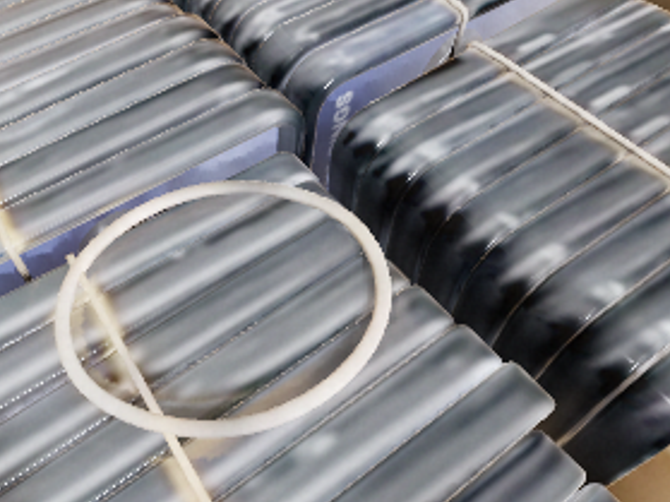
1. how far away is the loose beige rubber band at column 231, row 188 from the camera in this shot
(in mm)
107
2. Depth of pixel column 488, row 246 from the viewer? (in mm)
107
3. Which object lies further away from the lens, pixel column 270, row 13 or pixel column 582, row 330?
pixel column 270, row 13
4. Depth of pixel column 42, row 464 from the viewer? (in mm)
79
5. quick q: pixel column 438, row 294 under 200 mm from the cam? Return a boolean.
True
